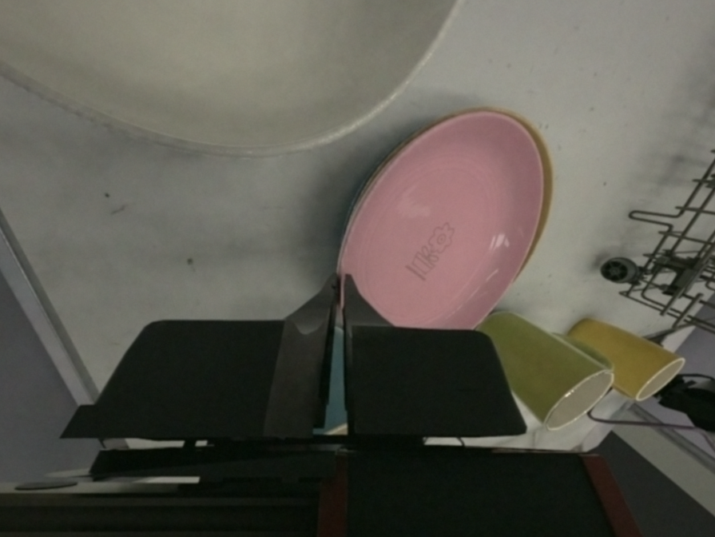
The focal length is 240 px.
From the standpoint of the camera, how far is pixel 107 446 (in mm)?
237

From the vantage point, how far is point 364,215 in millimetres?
151

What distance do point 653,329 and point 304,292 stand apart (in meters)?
0.790

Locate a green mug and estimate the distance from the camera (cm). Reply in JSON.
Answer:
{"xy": [555, 363], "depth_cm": 23.9}

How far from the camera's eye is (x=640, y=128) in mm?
254

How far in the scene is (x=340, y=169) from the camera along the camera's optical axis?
0.172 metres

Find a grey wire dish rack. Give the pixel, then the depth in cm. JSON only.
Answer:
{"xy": [685, 272], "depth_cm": 26.7}

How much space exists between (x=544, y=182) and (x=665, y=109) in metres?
0.198

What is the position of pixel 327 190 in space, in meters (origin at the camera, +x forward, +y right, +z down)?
(0.176, -0.024, -0.060)

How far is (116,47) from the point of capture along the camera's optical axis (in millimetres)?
64

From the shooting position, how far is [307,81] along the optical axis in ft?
0.283

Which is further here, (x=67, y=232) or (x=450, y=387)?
(x=67, y=232)

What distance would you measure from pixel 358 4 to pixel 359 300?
10.7 centimetres

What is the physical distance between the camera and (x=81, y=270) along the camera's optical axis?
14.8 cm

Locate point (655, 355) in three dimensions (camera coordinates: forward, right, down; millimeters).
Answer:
(332, 395, 113)

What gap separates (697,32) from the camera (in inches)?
8.72

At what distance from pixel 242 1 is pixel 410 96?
0.119m

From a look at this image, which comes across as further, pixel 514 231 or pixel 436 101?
pixel 514 231

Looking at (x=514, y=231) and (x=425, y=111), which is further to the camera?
(x=514, y=231)
